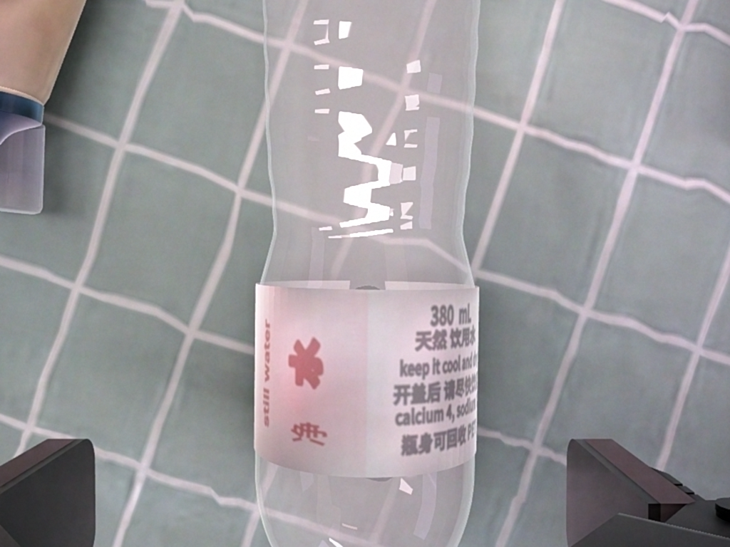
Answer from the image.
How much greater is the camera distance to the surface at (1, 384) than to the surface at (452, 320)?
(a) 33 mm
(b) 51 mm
(b)

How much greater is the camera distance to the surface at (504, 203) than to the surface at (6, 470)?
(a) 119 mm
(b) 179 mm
(a)

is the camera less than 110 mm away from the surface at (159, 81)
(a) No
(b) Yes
(a)

